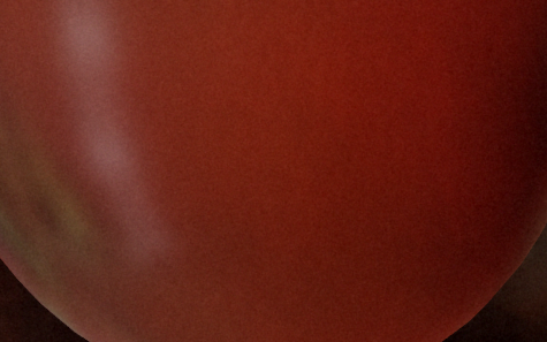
The camera sees pixel (150, 195) at a depth of five centimetres.
The depth at pixel (92, 98) is five centimetres.
Pixel (185, 190) sits five centimetres from the camera.
As the crow flies, pixel (92, 98) to pixel (185, 190) is one centimetre.
The distance from the camera to pixel (365, 225) comes out to five centimetres.
The distance between the lens and pixel (88, 153) is five centimetres.
The depth at pixel (144, 249) is five centimetres.
A string stretched from pixel (365, 225) to pixel (150, 195) would measure two centimetres.
